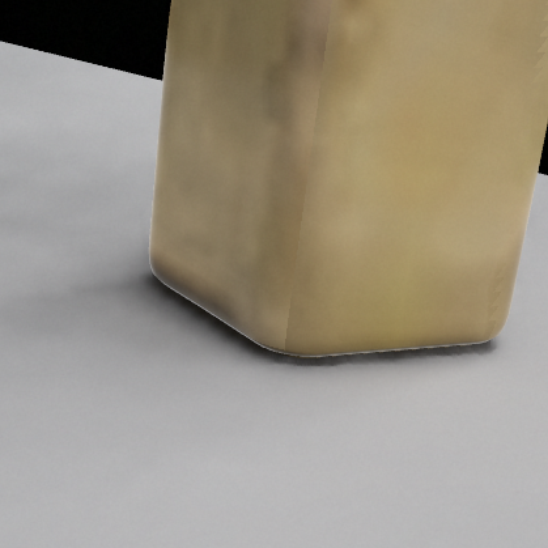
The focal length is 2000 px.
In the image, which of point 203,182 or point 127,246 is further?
point 127,246

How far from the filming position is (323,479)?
0.417 meters

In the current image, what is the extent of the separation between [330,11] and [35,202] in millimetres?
165

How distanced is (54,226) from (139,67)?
139.1cm

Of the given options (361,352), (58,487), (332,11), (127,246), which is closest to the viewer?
(58,487)

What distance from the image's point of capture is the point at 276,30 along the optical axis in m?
0.465

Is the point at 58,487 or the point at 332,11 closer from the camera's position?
the point at 58,487

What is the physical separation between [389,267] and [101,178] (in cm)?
16.9

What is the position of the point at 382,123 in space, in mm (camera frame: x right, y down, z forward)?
(25, -35, 467)

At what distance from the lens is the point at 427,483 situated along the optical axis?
42.3cm

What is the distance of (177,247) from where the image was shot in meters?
0.511

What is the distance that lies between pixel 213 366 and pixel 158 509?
0.087m

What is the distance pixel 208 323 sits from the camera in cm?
50.5

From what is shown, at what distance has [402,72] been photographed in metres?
0.465

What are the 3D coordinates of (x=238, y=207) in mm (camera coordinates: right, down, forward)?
(-9, -16, 484)

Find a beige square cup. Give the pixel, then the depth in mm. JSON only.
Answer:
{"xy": [393, 134], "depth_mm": 470}

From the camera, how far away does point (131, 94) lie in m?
0.753

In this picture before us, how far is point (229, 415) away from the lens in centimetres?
44.6
